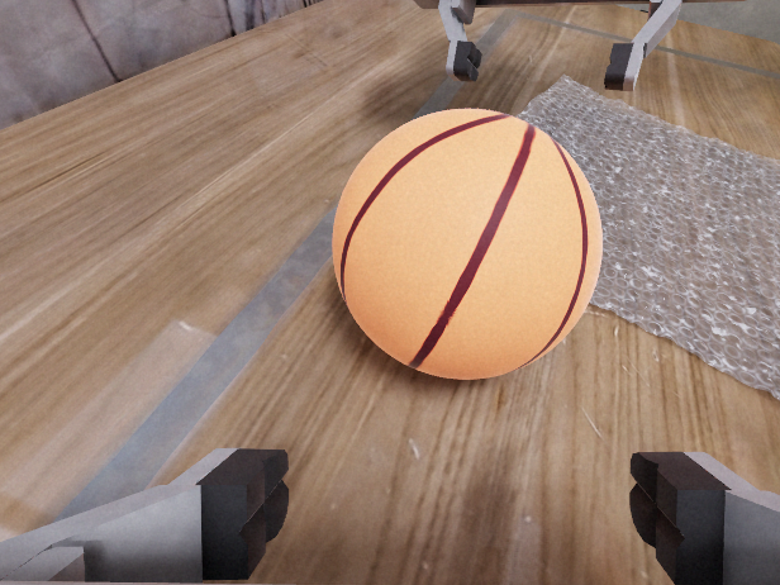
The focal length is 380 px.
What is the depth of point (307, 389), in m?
0.181
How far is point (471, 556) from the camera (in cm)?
14.6
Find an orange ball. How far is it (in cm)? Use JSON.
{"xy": [455, 204], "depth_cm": 11.6}
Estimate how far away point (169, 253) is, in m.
0.224
